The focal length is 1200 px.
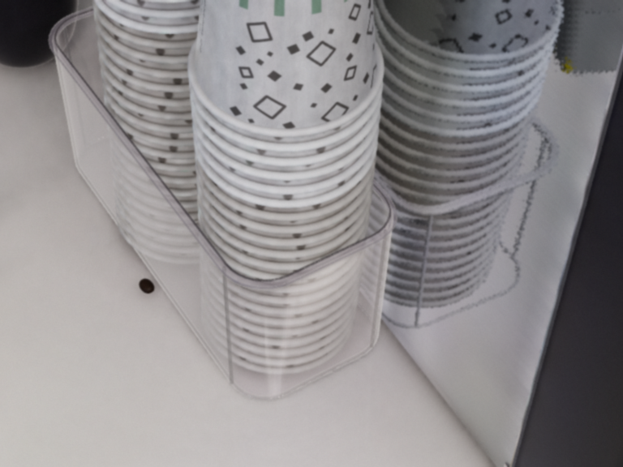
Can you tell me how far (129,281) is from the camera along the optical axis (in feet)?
2.381

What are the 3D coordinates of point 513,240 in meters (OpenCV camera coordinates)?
(0.089, 0.003, 0.536)

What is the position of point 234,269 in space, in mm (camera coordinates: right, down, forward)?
(-40, 19, 622)

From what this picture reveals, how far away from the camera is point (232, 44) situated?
50.8 cm

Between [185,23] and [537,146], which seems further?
[185,23]

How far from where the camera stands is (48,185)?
0.779 metres

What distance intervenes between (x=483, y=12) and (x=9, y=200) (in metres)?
0.391

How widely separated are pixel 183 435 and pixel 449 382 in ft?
0.483

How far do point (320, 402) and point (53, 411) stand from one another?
5.81 inches

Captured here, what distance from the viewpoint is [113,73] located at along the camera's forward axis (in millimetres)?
649

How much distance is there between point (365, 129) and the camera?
1.828ft

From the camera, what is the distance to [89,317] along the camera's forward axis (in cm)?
70.7

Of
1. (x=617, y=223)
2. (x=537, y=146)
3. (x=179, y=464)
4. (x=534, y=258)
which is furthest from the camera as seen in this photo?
(x=179, y=464)

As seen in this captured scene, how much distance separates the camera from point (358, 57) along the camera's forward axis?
52.3 centimetres

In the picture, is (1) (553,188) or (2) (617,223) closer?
(2) (617,223)

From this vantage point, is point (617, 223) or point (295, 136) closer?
point (617, 223)

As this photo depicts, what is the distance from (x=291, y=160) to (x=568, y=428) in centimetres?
17.6

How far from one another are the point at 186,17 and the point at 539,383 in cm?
24.7

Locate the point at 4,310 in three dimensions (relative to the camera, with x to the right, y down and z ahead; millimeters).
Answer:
(-182, 45, 710)

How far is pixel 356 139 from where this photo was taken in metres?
0.553

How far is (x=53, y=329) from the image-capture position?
0.701m

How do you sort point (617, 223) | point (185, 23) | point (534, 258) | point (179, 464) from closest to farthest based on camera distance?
point (617, 223) < point (534, 258) < point (185, 23) < point (179, 464)

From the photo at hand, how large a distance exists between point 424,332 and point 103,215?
23.0 centimetres
